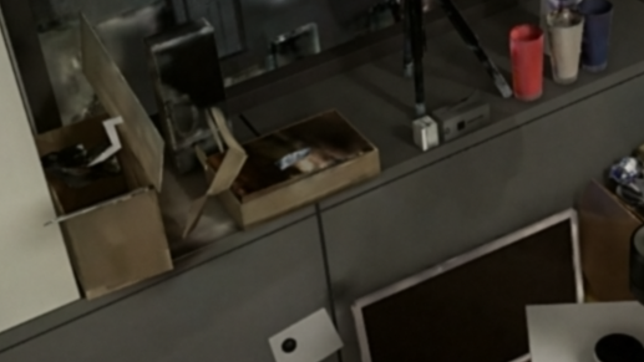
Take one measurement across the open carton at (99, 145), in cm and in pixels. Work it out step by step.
Physical size ≈ 60.5 cm
Edge pixels: (84, 15), (116, 289)
Size in pixels = √((116 − 84)² + (289 − 15)²) = 276 px
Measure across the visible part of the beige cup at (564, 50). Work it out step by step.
Physical size ≈ 17.9 cm
Edge pixels: (564, 8), (564, 84)
Size in pixels = 84 − 8 = 76 px
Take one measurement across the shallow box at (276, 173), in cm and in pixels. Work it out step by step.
Physical size ≈ 34.4 cm
Edge pixels: (218, 198), (364, 136)
Size in pixels = √((364 − 218)² + (198 − 136)²) = 159 px
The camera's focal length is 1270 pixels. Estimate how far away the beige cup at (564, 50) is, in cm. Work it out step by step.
Depth = focal length × physical size / size in pixels = 1270 × 17.9 / 76 = 299.1 cm
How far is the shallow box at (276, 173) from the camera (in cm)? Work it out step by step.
Depth = focal length × physical size / size in pixels = 1270 × 34.4 / 159 = 274.8 cm
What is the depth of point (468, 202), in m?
2.97
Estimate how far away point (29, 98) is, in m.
2.75
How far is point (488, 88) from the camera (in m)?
3.01
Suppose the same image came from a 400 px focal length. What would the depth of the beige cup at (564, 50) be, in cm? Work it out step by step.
Depth = focal length × physical size / size in pixels = 400 × 17.9 / 76 = 94.2 cm
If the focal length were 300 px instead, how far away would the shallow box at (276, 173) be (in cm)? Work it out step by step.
Depth = focal length × physical size / size in pixels = 300 × 34.4 / 159 = 64.9 cm
